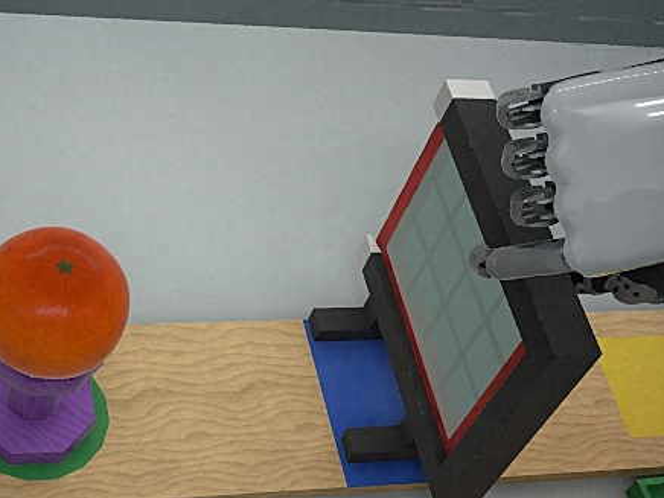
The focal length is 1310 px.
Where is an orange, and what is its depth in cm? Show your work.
Position in the image: (46, 322)
Edge pixels: (51, 227), (51, 379)
Apparent size = 379 - 227 = 152 px
Actual size ~ 7.1 cm
Depth = focal length * actual size / apparent size = 1310 * 7.1 / 152 = 61.2 cm
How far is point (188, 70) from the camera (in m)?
0.895
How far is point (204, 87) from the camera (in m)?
0.889
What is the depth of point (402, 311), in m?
0.734
